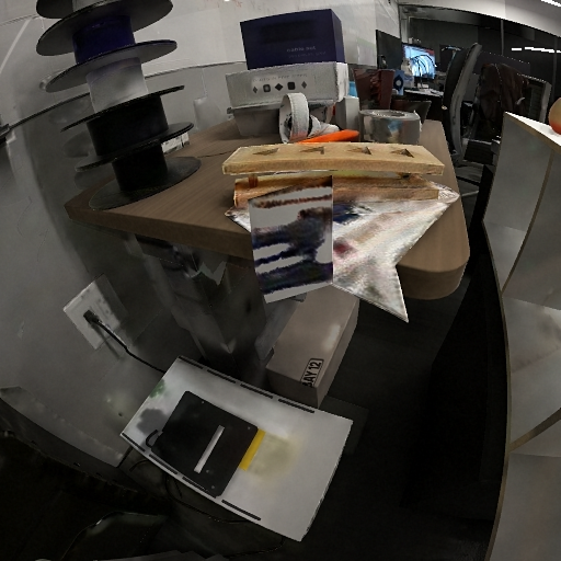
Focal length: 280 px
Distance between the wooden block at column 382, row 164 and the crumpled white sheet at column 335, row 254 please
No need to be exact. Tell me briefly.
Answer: The distance is about 11 cm.
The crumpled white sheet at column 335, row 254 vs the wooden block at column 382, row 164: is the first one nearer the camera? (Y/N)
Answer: Y
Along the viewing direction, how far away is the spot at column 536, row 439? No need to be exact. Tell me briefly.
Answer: That's 20 cm.
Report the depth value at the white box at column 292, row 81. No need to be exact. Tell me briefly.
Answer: 42 cm from the camera.
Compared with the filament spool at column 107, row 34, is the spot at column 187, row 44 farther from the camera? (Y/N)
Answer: Y
